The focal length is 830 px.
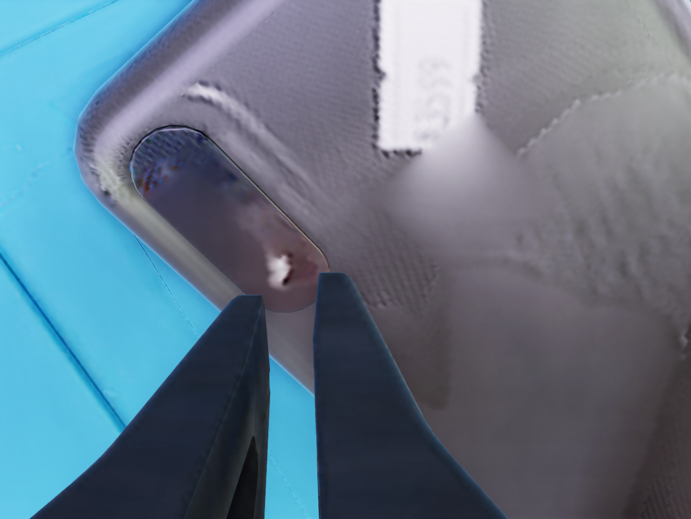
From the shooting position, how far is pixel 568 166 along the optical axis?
0.11m

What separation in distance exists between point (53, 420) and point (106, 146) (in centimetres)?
5.5

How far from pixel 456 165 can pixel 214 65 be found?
0.03 metres

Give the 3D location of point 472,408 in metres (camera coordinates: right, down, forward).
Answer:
(0.020, 0.023, 0.129)

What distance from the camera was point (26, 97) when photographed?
0.11 metres

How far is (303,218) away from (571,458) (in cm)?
6.1

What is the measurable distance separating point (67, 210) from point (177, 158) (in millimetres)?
25

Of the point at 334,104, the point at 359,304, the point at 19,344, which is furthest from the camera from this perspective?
the point at 19,344

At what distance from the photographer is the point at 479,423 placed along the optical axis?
0.426 ft

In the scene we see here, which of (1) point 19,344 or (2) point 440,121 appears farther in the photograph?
(1) point 19,344

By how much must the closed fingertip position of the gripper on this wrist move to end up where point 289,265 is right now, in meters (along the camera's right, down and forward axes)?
(-0.002, -0.006, 0.023)

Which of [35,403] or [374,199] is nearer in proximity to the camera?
[374,199]

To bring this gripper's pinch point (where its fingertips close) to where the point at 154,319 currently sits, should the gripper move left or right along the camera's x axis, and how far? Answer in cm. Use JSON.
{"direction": "left", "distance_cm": 2.5}

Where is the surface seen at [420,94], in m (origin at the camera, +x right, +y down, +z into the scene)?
(0.010, -0.021, 0.105)

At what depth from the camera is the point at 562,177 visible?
0.11m

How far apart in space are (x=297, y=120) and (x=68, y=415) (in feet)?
0.22

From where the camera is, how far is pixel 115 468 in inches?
2.18

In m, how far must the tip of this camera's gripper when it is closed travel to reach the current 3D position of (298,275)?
0.02

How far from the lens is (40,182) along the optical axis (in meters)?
0.12

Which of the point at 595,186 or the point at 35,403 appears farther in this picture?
the point at 35,403

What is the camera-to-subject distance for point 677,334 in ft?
0.41

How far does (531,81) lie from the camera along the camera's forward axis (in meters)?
0.10

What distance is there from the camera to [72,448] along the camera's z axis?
0.14 meters

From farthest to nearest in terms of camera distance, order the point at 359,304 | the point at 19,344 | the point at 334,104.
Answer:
the point at 19,344 → the point at 334,104 → the point at 359,304

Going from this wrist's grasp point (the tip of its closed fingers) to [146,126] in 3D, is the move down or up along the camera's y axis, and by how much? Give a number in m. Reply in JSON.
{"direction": "up", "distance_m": 0.024}

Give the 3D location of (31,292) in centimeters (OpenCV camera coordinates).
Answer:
(-4.9, 0.5, 12.8)

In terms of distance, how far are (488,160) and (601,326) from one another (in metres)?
0.03
